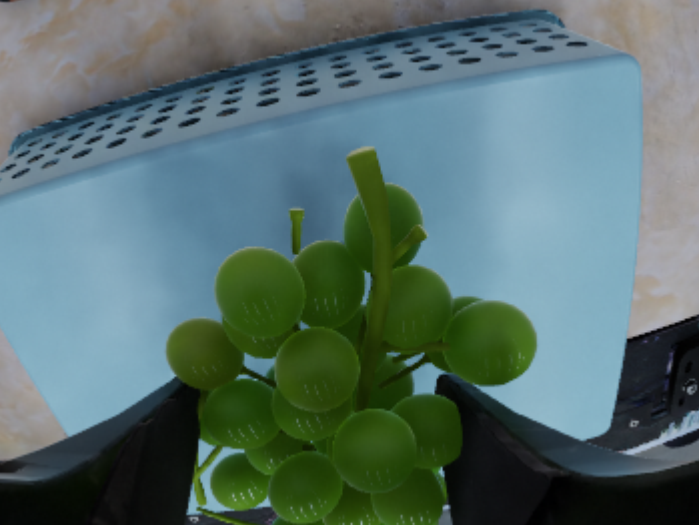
pixel x=413, y=179 camera depth (meters): 0.183
foreground pick, pixel x=383, y=225 vs pixel x=205, y=151: pixel x=383, y=225
pixel x=165, y=63 camera depth (meters): 0.233
pixel x=399, y=441 depth from viewpoint (meters): 0.106
